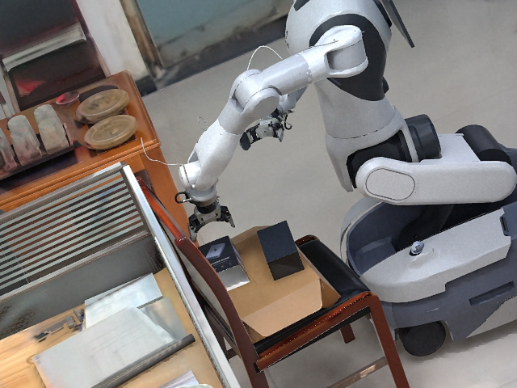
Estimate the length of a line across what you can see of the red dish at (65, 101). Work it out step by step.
Real size ≈ 9.4 cm
Edges: (58, 104), (79, 93)
Apparent size = √((79 - 58)² + (104 - 93)²) = 24 px
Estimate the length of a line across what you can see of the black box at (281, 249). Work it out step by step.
Real size ≈ 9.5 cm
Edges: (265, 256), (295, 244)
Apparent size = √((295 - 265)² + (256 - 244)²) = 32 px
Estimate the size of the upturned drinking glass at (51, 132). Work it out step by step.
Real size ≈ 12.2 cm
Edges: (46, 119), (58, 150)
Apparent size = √((58 - 46)² + (150 - 119)²) = 33 px
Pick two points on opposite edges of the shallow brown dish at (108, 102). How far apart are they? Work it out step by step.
Real size ≈ 20.9 cm
Edges: (76, 116), (128, 95)
Apparent size = √((128 - 76)² + (116 - 95)²) = 56 px
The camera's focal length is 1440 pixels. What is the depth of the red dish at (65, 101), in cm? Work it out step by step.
Depth = focal length · real size / apparent size = 1440 · 9.4 / 24 = 564.0 cm
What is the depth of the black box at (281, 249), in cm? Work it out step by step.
Depth = focal length · real size / apparent size = 1440 · 9.5 / 32 = 427.5 cm
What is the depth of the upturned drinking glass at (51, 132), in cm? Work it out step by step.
Depth = focal length · real size / apparent size = 1440 · 12.2 / 33 = 532.4 cm
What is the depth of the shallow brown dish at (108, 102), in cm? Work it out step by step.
Depth = focal length · real size / apparent size = 1440 · 20.9 / 56 = 537.4 cm
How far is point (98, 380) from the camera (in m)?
3.655
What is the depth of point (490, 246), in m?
4.355
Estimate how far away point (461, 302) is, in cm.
439.2
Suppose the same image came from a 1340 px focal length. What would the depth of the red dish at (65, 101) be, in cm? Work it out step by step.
Depth = focal length · real size / apparent size = 1340 · 9.4 / 24 = 524.8 cm
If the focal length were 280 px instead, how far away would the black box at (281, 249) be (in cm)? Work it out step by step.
Depth = focal length · real size / apparent size = 280 · 9.5 / 32 = 83.1 cm
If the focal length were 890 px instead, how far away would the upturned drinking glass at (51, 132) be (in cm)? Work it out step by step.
Depth = focal length · real size / apparent size = 890 · 12.2 / 33 = 329.0 cm
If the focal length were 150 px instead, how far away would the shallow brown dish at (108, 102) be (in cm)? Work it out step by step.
Depth = focal length · real size / apparent size = 150 · 20.9 / 56 = 56.0 cm
